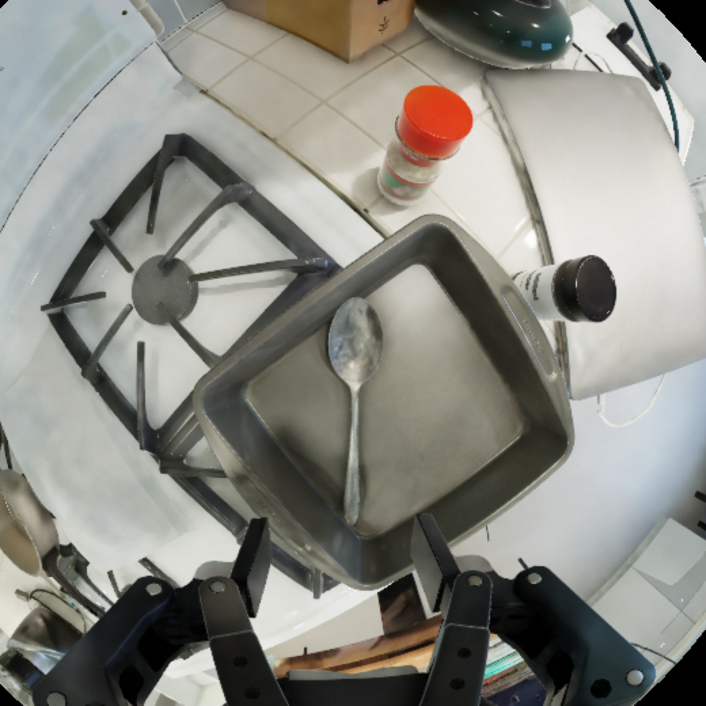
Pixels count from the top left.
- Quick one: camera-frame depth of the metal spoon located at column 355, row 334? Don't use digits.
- Twenty-four centimetres.
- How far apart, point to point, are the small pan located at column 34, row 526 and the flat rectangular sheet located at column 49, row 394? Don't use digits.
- Seventeen centimetres.
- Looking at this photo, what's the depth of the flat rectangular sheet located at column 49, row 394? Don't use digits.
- Twenty-seven centimetres.
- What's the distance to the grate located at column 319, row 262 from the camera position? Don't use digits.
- Twenty-five centimetres.
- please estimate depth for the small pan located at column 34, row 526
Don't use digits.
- Twenty-two centimetres.
